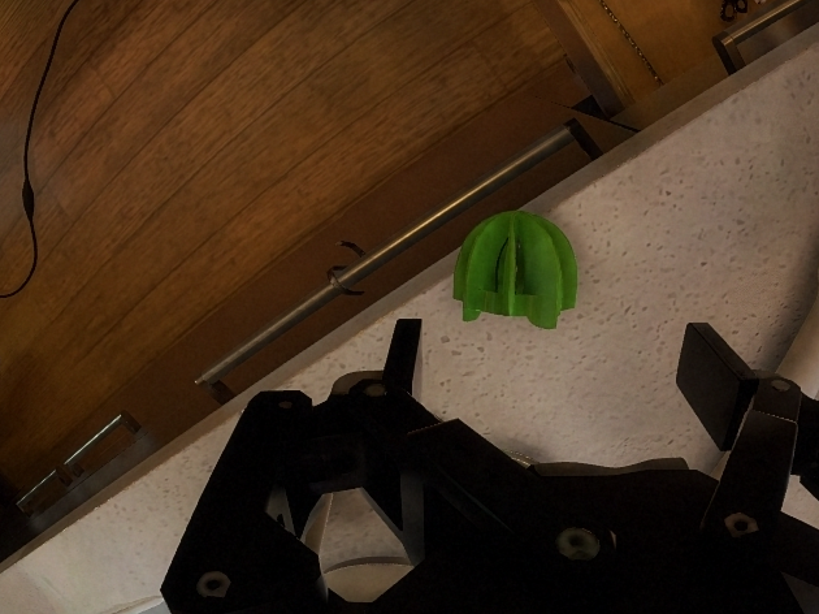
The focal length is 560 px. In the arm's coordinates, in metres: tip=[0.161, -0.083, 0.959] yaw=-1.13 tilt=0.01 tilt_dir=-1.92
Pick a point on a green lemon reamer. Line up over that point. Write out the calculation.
Green lemon reamer: pixel (537, 289)
Where the gripper would land: (468, 112)
Offset right in the image ≈ 0.007 m
Offset up in the image ≈ -0.015 m
Image right, in the arm's axes = (cos(yaw), sin(yaw)) = (cos(-1.13), sin(-1.13)) = (0.427, -0.904)
Image up, in the arm's axes = (-sin(yaw), cos(yaw)) = (0.904, 0.427)
Move = offset right × image right + offset up × image up = 0.007 × (0.427, -0.904) + (-0.015) × (0.904, 0.427) = (-0.011, -0.013) m
Target = tip + move = (0.161, -0.083) + (-0.011, -0.013) = (0.150, -0.096) m
Distance to move = √((-0.011)² + (-0.013)²) = 0.017 m
Lined up already (within 0.02 m)? 0.017 < 0.02, so yes
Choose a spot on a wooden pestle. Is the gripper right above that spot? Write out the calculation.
Wooden pestle: pixel (809, 354)
Where the gripper would land: (468, 112)
Offset right in the image ≈ 0.175 m
Offset up in the image ≈ -0.058 m
Image right, in the arm's axes = (cos(yaw), sin(yaw)) = (cos(-1.13), sin(-1.13)) = (0.427, -0.904)
Image up, in the arm's axes = (-sin(yaw), cos(yaw)) = (0.904, 0.427)
Move = offset right × image right + offset up × image up = 0.175 × (0.427, -0.904) + (-0.058) × (0.904, 0.427) = (0.022, -0.183) m
Target = tip + move = (0.161, -0.083) + (0.022, -0.183) = (0.183, -0.266) m
Distance to move = √(0.022² + (-0.183)²) = 0.184 m
Lined up (within 0.02 m)? 0.184 ≥ 0.02, so no
